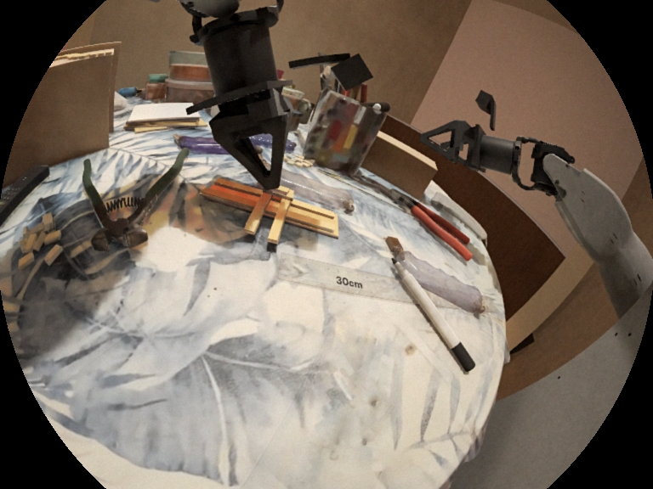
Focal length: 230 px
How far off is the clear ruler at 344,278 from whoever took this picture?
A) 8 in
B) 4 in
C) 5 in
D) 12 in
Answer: A) 8 in
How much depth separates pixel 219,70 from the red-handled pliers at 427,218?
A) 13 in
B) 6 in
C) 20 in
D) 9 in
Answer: D) 9 in
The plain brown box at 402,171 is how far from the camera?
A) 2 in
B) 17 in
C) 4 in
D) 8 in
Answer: B) 17 in
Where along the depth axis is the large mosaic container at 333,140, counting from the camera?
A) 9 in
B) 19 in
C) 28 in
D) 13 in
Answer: D) 13 in
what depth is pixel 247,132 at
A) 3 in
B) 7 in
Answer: B) 7 in
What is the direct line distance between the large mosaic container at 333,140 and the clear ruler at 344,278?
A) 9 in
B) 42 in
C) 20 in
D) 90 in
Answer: A) 9 in
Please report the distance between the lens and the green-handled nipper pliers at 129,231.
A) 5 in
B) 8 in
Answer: A) 5 in
